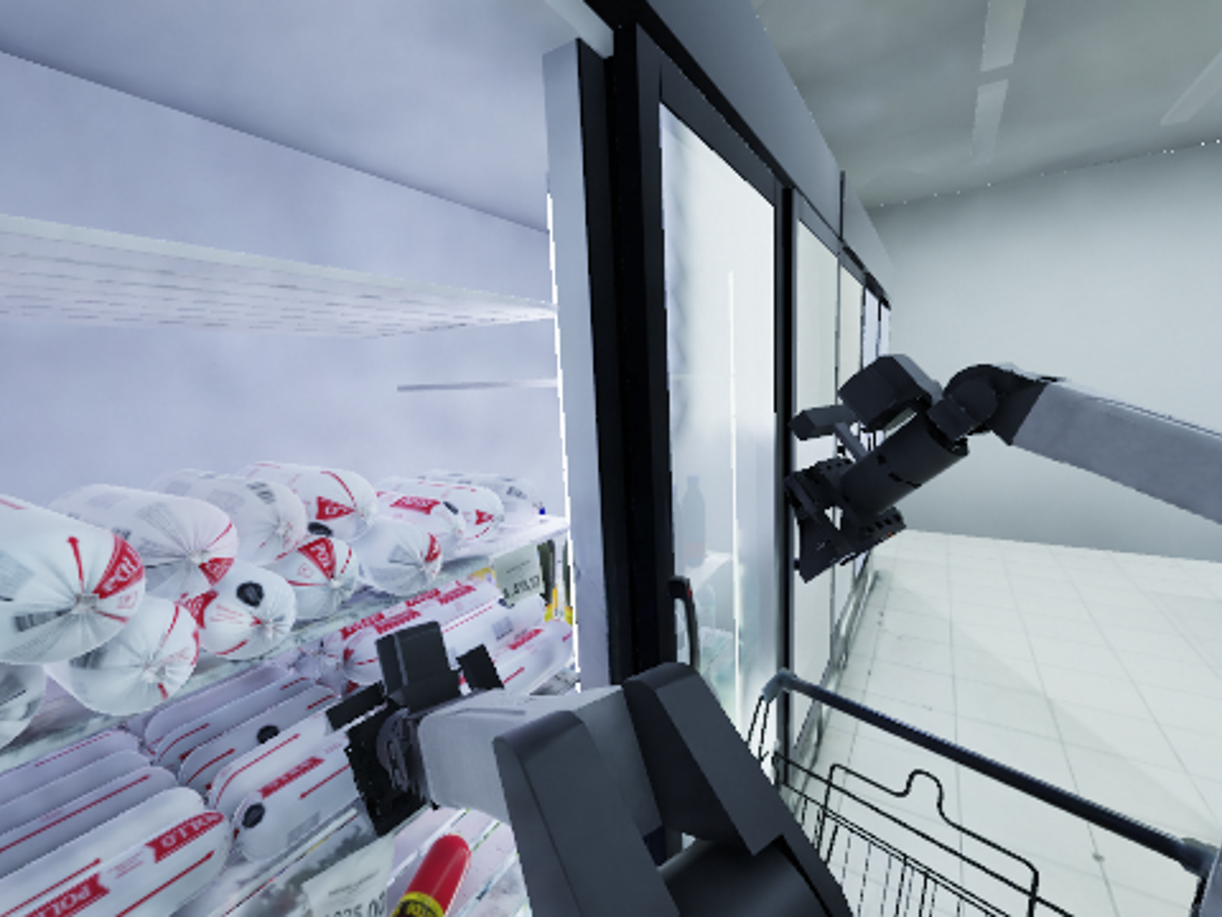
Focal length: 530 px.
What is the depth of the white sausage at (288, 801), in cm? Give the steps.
Real size: about 6.2 cm
Opposite edges: (272, 780), (310, 831)
Size in pixels = sqrt((310 - 272)^2 + (831 - 780)^2) = 64 px
Distance = focal length * real size / size in pixels = 530 * 6.2 / 64 = 51.3 cm
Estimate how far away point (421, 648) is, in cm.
43.8
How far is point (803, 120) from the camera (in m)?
1.34
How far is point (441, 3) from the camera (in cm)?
58.4
